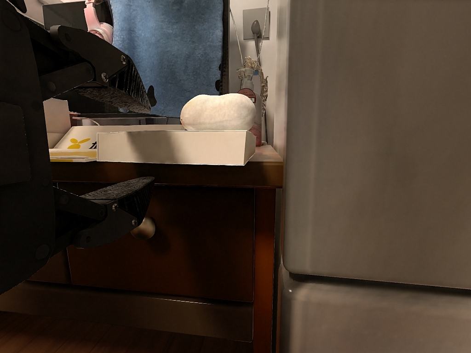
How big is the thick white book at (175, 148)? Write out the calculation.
True size ~ 13.8 cm
Edges: (96, 148), (255, 148)
Size in pixels = 255 - 96 = 159 px
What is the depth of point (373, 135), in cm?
15.0
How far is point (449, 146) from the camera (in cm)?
14.4
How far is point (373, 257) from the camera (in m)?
0.164
